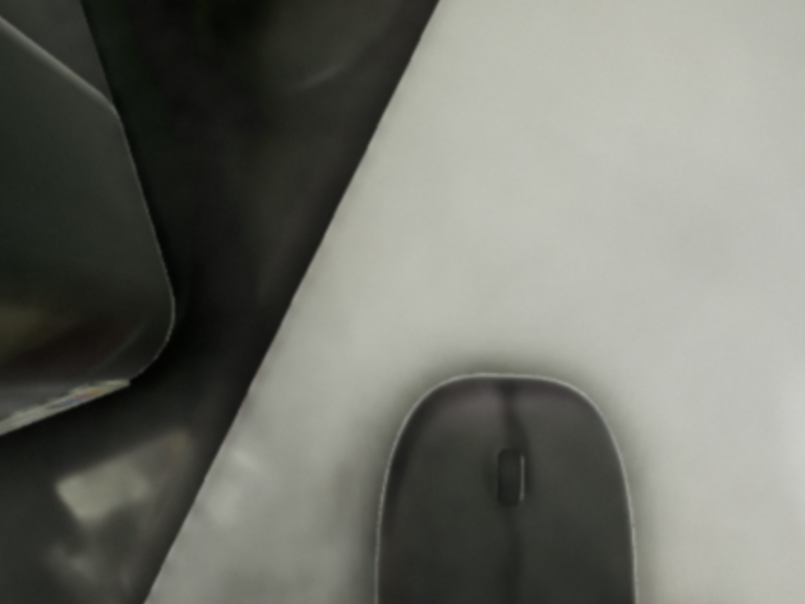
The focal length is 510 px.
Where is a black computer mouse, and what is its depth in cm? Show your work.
Location: (550, 591)
Endpoints: (377, 548), (633, 548)
Size in the image = 633 − 377 = 256 px
Actual size ≈ 5.4 cm
Distance from the camera = focal length × actual size ÷ size in the image = 510 × 5.4 ÷ 256 = 10.8 cm
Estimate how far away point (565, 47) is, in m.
0.14
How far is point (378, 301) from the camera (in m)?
0.13
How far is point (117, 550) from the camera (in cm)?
15.1
